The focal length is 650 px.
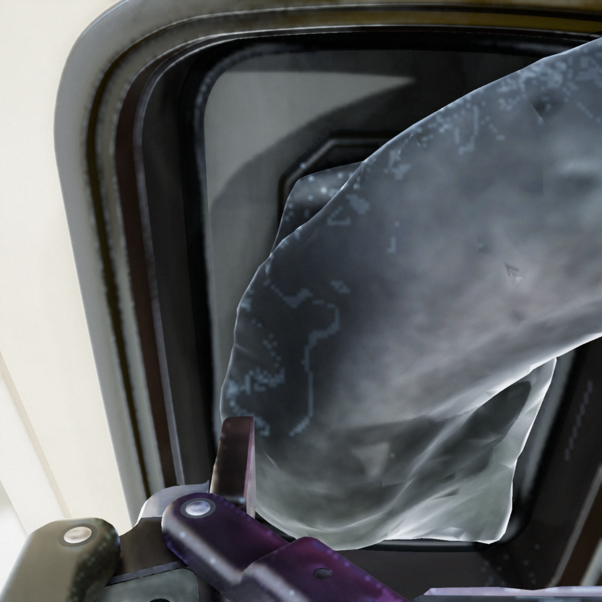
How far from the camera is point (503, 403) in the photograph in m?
0.178

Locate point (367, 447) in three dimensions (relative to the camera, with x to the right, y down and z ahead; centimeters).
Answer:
(1.6, 3.5, 15.4)

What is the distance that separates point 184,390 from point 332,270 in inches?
3.34

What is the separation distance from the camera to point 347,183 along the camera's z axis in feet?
0.422

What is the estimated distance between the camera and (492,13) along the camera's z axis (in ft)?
0.381

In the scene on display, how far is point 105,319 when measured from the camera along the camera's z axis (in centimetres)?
15.3

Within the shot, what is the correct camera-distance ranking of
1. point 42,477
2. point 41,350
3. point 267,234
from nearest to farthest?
1. point 267,234
2. point 41,350
3. point 42,477

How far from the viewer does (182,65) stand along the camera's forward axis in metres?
0.148

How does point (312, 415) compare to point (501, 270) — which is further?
point (312, 415)

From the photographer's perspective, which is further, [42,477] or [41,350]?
[42,477]

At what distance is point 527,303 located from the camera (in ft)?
0.405

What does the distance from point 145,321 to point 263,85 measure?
6.6 centimetres

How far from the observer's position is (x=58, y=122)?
12.7 centimetres

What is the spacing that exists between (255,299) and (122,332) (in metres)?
0.037

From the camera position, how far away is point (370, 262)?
0.416 feet

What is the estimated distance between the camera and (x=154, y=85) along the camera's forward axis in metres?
0.138

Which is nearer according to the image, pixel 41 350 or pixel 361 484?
pixel 361 484

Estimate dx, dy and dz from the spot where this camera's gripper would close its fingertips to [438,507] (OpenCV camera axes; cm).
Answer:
(1.0, 3.1, 3.3)

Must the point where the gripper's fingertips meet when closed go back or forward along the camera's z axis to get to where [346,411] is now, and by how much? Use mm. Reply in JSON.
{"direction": "back", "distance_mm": 22}

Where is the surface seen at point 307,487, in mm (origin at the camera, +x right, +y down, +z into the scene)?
(2, 47, 164)

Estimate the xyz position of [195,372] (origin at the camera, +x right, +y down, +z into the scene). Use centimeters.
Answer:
(-3.3, 2.3, 20.6)

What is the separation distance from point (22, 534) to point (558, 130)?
46.9 centimetres

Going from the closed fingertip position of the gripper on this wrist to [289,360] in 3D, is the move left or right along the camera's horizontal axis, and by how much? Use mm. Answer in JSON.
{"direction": "left", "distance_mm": 35}

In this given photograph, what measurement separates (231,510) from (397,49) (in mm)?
111

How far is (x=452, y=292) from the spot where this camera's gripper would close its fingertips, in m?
0.054

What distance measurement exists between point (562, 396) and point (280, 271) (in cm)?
11.8

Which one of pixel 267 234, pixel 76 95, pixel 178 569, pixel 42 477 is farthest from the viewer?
pixel 42 477
